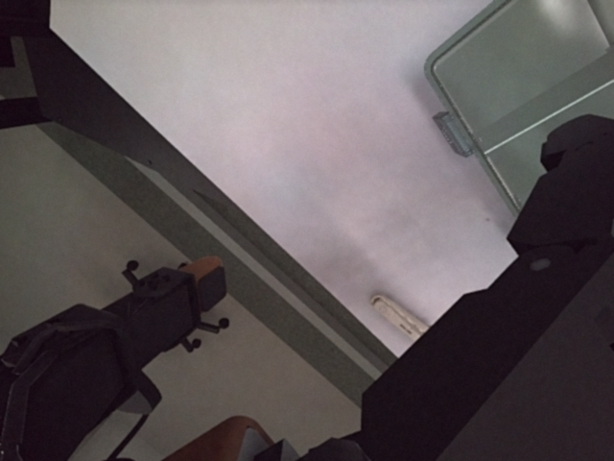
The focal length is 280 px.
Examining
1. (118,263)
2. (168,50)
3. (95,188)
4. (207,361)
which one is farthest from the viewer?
(207,361)

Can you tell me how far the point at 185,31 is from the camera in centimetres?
19.5

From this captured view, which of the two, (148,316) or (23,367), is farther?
(148,316)

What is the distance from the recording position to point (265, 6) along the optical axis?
0.171 m

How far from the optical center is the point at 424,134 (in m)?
0.175

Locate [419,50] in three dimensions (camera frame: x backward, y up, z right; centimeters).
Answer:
(-15.6, 10.0, 6.2)

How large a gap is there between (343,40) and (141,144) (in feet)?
1.830

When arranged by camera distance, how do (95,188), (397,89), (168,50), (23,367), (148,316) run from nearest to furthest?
(23,367) → (148,316) → (397,89) → (168,50) → (95,188)

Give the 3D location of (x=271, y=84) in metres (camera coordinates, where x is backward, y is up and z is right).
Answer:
(-0.192, 0.100, -0.024)

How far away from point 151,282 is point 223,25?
6.63 inches

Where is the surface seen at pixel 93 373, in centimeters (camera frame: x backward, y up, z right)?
(-10.7, -5.4, -8.1)

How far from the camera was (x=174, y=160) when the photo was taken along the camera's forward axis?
1.882ft

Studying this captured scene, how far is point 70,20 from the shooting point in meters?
0.222

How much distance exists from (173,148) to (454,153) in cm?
53.7

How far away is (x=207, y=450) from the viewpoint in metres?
0.064

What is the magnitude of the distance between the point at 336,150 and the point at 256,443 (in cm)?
17.3

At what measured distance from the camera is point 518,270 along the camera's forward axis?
0.057 m

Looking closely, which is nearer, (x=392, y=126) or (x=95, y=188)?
(x=392, y=126)

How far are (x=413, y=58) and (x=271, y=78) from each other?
9.0 cm

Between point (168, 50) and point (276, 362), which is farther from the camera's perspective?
point (276, 362)

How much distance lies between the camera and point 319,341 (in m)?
1.325

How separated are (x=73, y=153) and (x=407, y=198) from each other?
1.613m

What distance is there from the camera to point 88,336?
0.341 ft
